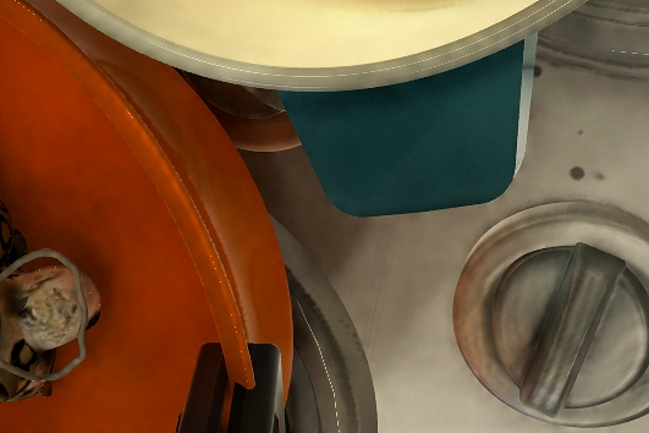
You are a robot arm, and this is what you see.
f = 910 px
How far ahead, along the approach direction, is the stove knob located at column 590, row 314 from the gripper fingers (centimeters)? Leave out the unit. 1.9
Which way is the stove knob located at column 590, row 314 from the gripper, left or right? right
